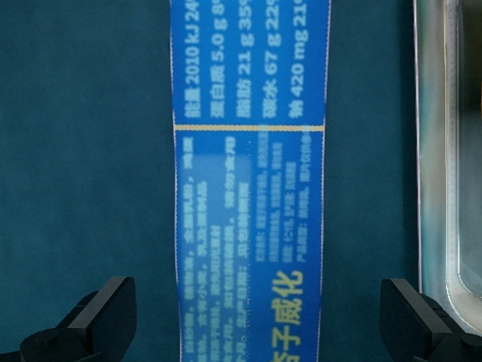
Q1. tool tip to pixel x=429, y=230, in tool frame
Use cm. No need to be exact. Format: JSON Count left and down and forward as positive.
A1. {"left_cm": -7, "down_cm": -2, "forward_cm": 2}

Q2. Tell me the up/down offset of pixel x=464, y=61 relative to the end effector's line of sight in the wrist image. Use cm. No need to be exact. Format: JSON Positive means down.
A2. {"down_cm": -9}

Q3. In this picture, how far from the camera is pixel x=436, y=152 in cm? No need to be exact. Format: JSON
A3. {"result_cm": 16}

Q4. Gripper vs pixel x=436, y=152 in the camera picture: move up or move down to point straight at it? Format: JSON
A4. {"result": "up"}

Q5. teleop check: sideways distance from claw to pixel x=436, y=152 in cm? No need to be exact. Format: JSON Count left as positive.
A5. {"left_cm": -7}

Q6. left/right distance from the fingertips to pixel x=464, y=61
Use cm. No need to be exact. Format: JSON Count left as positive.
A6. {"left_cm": -8}

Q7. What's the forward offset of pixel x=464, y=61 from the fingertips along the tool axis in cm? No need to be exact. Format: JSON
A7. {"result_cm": 4}

